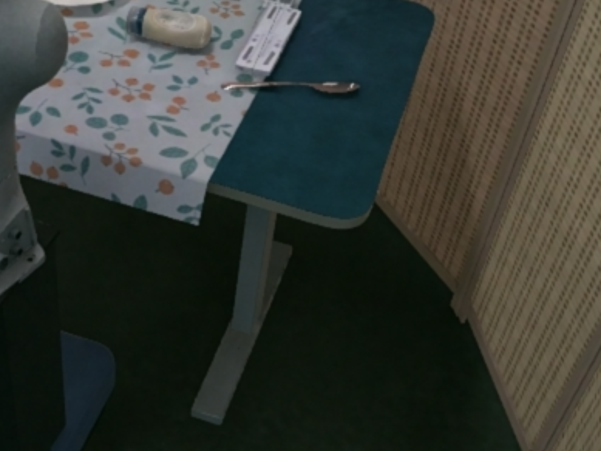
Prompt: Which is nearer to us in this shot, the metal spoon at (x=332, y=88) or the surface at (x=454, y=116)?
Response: The metal spoon at (x=332, y=88).

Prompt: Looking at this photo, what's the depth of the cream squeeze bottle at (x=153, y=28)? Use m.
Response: 1.67 meters.

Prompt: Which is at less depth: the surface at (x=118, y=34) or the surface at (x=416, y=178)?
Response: The surface at (x=118, y=34).

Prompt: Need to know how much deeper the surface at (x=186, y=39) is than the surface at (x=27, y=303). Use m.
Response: 0.34 meters.

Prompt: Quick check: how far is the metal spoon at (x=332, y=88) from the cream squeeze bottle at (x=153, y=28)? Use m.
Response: 0.33 meters.

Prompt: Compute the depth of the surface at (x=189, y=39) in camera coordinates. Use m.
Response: 1.67 meters.

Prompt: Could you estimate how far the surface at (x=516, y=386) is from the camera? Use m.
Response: 2.01 meters.

